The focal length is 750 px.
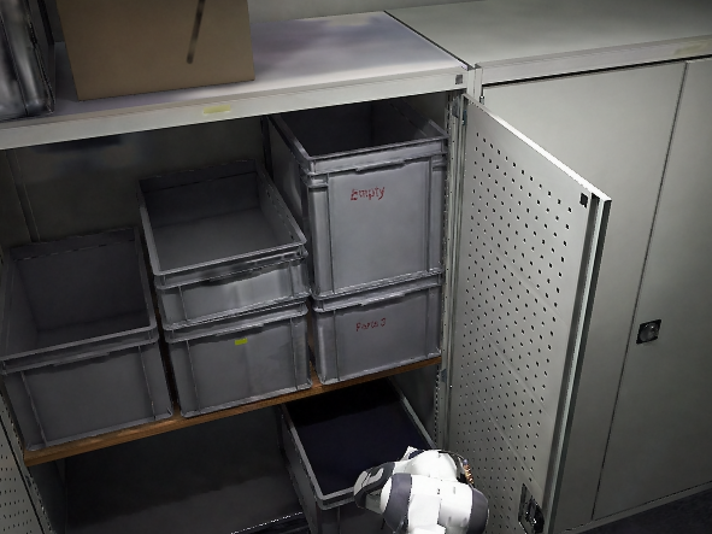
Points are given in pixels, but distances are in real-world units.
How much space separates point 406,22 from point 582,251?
43.23 inches

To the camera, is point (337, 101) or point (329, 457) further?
point (329, 457)

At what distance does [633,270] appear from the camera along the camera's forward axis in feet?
7.865

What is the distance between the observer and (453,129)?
197.0 centimetres

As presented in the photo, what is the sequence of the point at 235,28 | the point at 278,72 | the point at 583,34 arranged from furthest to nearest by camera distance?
the point at 583,34, the point at 278,72, the point at 235,28

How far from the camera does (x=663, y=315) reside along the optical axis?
2554mm

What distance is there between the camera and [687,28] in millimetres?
2144

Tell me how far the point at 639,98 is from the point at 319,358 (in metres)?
1.176

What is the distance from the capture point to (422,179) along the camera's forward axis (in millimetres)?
2022

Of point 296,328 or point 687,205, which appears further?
point 687,205

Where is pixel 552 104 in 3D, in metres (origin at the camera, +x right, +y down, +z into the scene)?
(0.520, -0.431, 1.978)

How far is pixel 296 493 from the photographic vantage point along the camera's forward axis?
256.9cm

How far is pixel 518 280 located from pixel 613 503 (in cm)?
173.1

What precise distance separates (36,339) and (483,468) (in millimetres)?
1483

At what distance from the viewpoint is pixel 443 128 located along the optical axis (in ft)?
6.875

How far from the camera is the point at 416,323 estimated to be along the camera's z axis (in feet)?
7.422

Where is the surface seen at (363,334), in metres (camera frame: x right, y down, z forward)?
(0.022, 0.198, 2.215)
